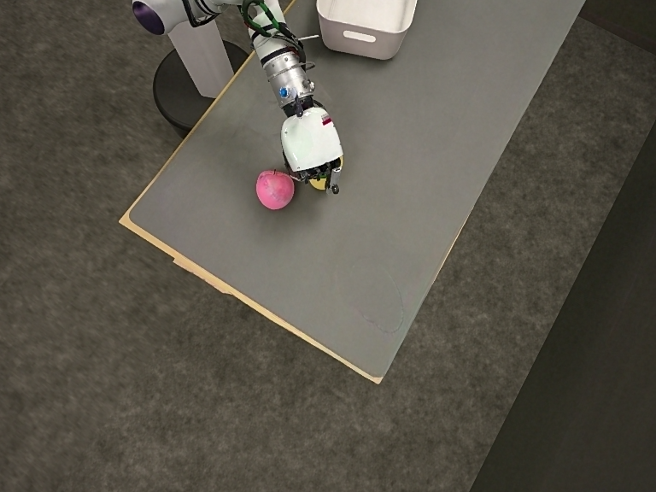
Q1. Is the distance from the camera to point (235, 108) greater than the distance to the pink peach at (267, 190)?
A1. yes

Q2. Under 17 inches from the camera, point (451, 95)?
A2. no

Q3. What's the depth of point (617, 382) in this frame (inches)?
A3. 39.6

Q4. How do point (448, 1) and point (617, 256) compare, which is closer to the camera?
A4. point (448, 1)

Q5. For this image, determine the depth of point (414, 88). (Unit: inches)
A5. 31.7

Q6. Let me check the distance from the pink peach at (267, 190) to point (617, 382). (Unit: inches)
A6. 44.7

